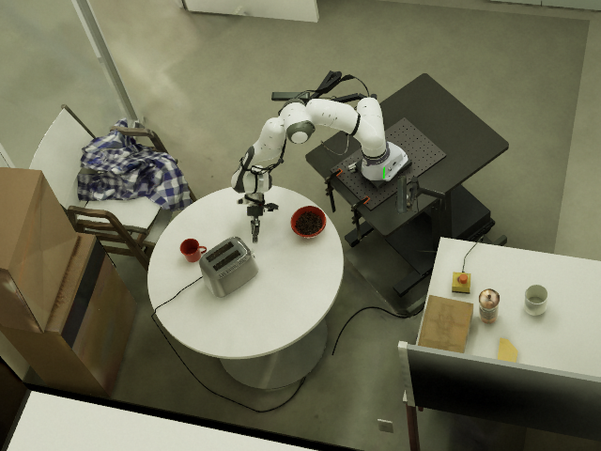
How far is it from the white cup @ (538, 291) over to the red bowl @ (322, 215) (centimeters)? Reply in plain English.
Answer: As the crow flies, the white cup @ (538, 291) to the red bowl @ (322, 215) is 104 centimetres.
Depth estimate for the silver toaster @ (224, 262), please. Answer in centimeters. Reply in plain English.
Answer: The scene depth at the silver toaster @ (224, 262) is 453 centimetres.
distance camera the point at (357, 340)
Answer in centimeters. Reply in plain English.
Answer: The estimated depth of the point at (357, 340) from the camera is 524 centimetres.
